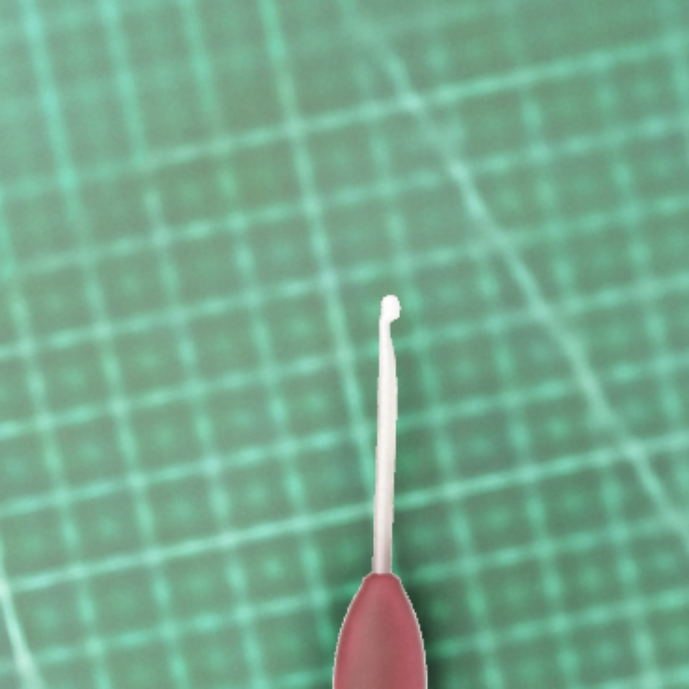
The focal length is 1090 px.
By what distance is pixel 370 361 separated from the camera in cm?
14.3

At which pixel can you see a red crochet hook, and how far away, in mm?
(374, 658), 132 mm

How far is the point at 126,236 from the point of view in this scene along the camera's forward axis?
0.145 m

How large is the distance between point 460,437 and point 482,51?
1.97 inches

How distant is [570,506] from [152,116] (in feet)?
0.244

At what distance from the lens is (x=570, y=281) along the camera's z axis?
0.471ft

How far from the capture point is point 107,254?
14.4cm

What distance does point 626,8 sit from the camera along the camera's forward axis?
0.146 metres

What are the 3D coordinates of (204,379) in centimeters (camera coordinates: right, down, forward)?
(-1.8, 0.5, 14.3)

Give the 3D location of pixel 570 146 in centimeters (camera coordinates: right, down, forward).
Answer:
(2.9, -2.5, 14.5)

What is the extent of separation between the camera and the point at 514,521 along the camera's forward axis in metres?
0.142

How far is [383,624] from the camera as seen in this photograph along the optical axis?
0.132 m

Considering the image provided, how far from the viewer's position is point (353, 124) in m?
0.145
